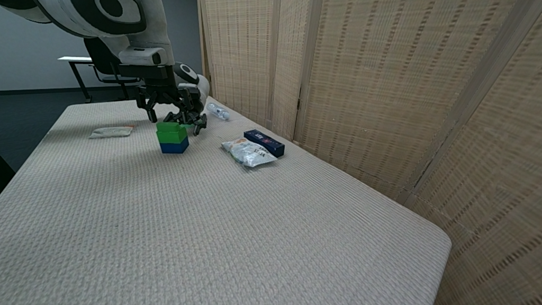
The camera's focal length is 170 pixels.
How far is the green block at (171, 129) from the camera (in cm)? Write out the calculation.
Real size ~ 6.3 cm
Endpoints: (171, 122), (171, 142)
Apparent size = 142 - 122 = 20 px
Distance = focal length * real size / apparent size = 170 * 6.3 / 20 = 53.5 cm
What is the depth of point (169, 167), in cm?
47.5
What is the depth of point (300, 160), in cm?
55.2
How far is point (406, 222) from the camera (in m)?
0.363
